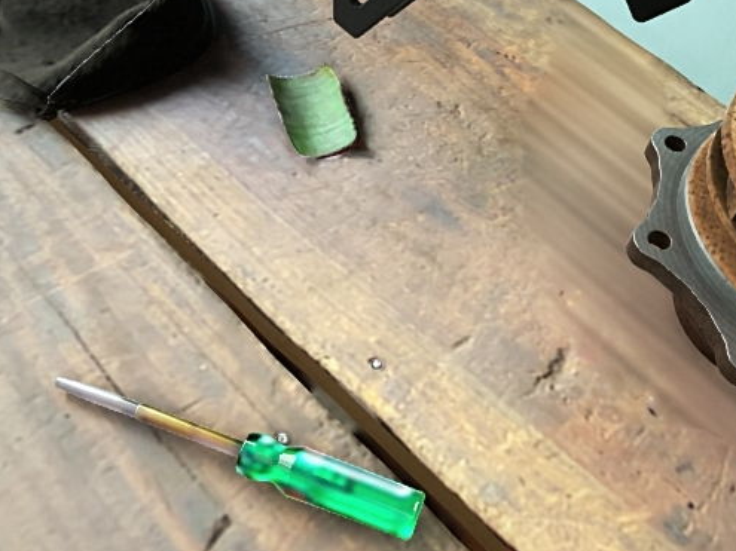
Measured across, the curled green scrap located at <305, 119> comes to 5 cm.
